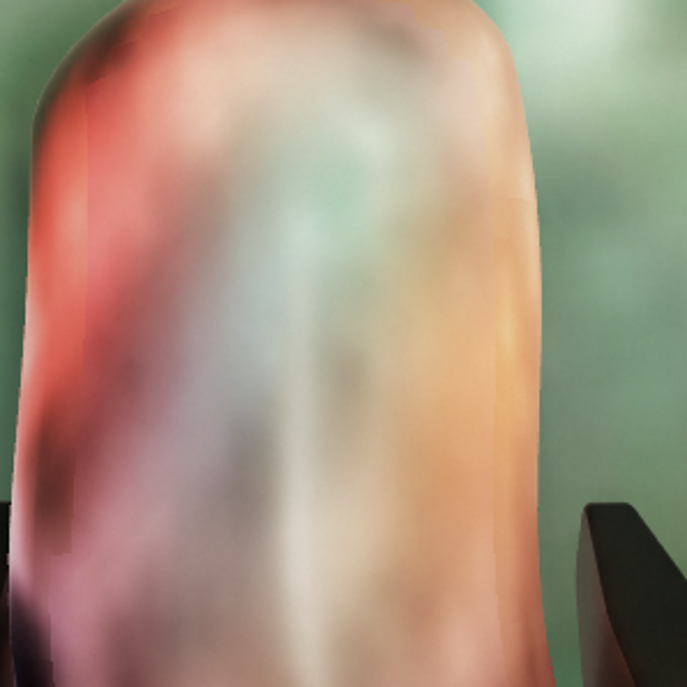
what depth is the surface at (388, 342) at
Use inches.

Somewhere near 5 inches.

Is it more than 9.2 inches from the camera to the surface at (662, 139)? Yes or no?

No.

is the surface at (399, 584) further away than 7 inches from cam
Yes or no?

No.

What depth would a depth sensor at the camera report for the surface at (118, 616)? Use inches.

That's 5 inches.

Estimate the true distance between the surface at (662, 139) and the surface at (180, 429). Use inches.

Somewhere around 3 inches.

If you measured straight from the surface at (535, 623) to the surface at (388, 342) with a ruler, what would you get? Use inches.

Just about 1 inch.

